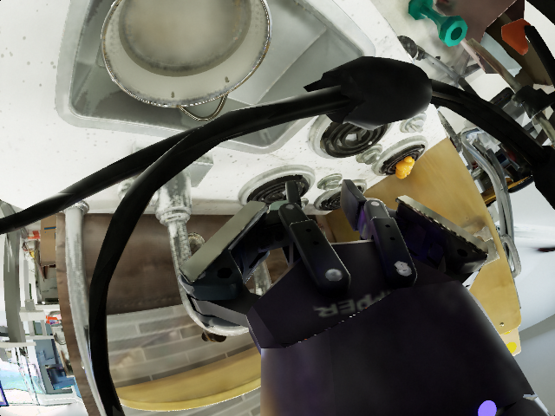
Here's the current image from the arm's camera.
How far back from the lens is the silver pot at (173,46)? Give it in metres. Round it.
0.18 metres
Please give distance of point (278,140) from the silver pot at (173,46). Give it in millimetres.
162 millimetres
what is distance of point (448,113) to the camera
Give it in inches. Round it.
57 inches
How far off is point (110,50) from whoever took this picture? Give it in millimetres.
121 millimetres
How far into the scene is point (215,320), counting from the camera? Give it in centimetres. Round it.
9 centimetres
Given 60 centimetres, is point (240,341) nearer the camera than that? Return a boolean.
true
